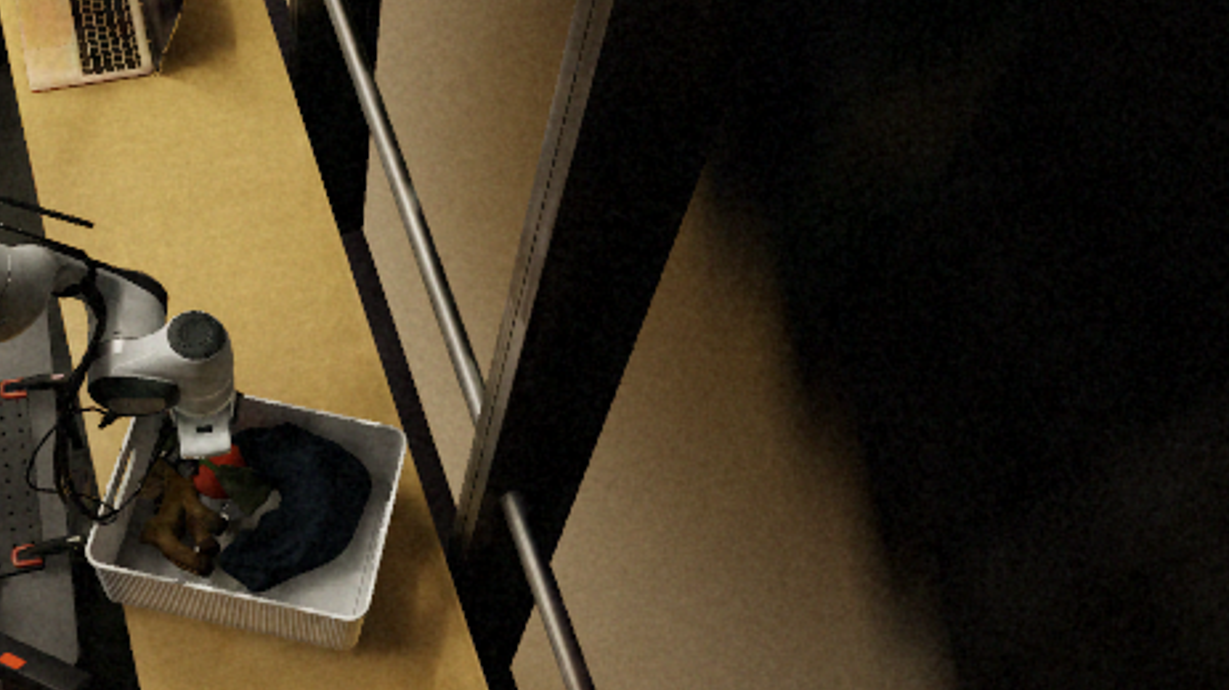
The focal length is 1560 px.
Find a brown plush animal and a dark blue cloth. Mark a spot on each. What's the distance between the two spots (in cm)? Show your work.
Brown plush animal: at (195, 516), depth ≈ 221.9 cm
Dark blue cloth: at (338, 484), depth ≈ 226.0 cm
Difference in the image plane ≈ 20.2 cm
Depth difference = 226.0 - 221.9 = 4.1 cm
Total distance = √(difference in the image plane² + depth difference²) = √(20.2² + 4.1²) = 20.6 cm
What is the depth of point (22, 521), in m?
2.232
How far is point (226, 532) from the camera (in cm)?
227.6
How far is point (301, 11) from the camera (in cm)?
278.6
